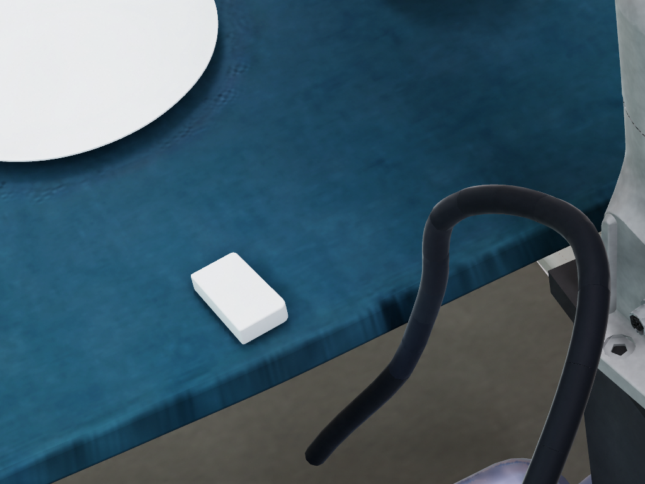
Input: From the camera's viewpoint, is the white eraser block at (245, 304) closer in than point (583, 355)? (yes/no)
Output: no
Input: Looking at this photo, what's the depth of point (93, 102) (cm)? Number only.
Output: 141
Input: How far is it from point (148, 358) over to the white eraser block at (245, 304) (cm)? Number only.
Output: 6
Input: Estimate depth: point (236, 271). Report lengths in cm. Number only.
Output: 127
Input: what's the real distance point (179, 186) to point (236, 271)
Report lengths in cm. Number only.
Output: 10
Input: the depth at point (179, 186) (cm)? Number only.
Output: 135
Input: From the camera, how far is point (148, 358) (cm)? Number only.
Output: 125
